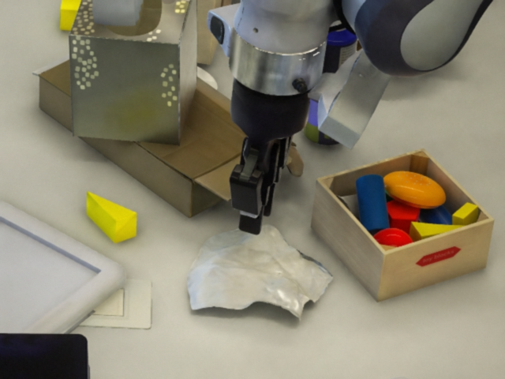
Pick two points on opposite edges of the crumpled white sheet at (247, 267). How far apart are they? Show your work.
True size: about 14.0 cm
Edges: (193, 262), (332, 277)
Size in pixels = sqrt((332 - 193)^2 + (277 - 262)^2) = 140 px
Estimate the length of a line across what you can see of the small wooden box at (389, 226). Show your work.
True size: about 15.6 cm
Edges: (327, 246), (475, 200)
Size in pixels = sqrt((475 - 327)^2 + (246 - 200)^2) = 155 px
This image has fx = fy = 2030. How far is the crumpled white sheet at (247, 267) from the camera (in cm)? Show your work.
Depth = focal length * true size / size in pixels = 2030 * 14.0 / 140 = 203.0 cm
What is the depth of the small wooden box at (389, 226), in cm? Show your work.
Depth = focal length * true size / size in pixels = 2030 * 15.6 / 155 = 204.3 cm
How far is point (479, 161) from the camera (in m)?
2.20
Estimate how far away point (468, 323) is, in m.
1.99
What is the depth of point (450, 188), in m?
2.07
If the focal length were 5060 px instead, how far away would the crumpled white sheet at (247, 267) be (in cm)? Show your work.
Depth = focal length * true size / size in pixels = 5060 * 14.0 / 140 = 506.0 cm
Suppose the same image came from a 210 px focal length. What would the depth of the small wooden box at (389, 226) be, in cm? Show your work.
Depth = focal length * true size / size in pixels = 210 * 15.6 / 155 = 21.1 cm
